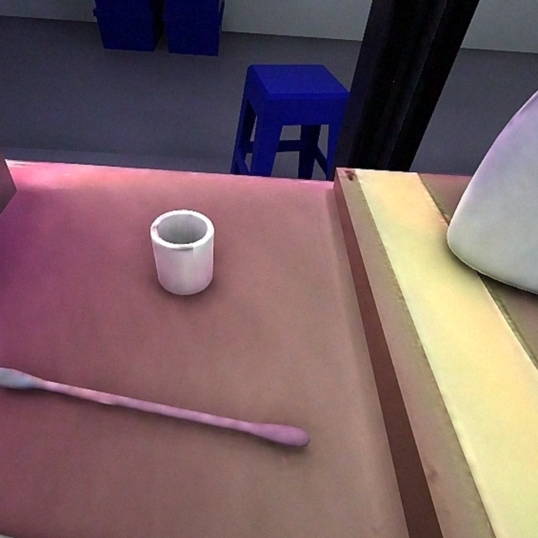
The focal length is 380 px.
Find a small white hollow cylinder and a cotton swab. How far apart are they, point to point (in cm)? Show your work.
Small white hollow cylinder: pixel (185, 274), depth ~ 10.2 cm
Cotton swab: pixel (8, 376), depth ~ 8.4 cm
Gap in the image plane ~ 4.3 cm
Depth gap = 10.2 - 8.4 = 1.8 cm
Straight-line distance = sqrt(gap in the image plane**2 + depth gap**2) = sqrt(4.3**2 + 1.8**2) = 4.7 cm
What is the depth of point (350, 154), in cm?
59.5
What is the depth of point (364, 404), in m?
0.090
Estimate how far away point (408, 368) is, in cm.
8.3
